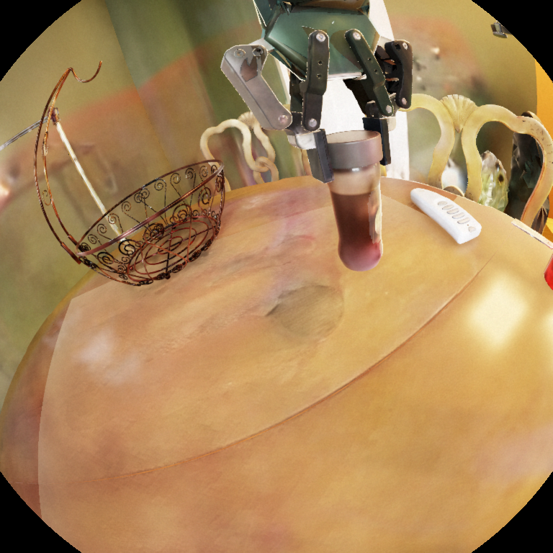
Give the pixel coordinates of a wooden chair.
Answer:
(446, 111)

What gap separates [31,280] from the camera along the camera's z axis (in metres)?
0.686

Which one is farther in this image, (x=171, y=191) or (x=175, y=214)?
(x=171, y=191)

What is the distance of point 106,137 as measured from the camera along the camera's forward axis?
0.941 meters

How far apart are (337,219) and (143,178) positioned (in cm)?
152.0

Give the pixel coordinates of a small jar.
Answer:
(361, 190)

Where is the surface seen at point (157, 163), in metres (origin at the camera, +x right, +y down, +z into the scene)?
(-0.814, -0.775, 1.319)

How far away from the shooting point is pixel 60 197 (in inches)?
30.93

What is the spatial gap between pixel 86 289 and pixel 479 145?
2.292m

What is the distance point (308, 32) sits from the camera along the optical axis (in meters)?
0.082

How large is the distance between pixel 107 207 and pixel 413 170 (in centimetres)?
213.8

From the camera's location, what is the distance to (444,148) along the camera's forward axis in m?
0.369

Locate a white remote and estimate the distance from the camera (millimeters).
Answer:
(461, 219), 232 millimeters

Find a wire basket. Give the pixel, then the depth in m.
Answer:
(97, 249), 0.227 m

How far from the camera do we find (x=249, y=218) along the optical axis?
411 mm

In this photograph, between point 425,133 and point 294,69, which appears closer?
point 294,69

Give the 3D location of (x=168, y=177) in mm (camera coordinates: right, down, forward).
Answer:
(-764, -703, 1432)

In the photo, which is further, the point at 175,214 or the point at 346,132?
the point at 175,214

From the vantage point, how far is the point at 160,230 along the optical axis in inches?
18.58

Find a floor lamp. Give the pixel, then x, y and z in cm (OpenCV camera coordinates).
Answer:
(60,127), at (-64.7, -44.7, 37.3)

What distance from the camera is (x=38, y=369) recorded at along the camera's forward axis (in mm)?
272

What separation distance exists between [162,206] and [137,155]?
399mm
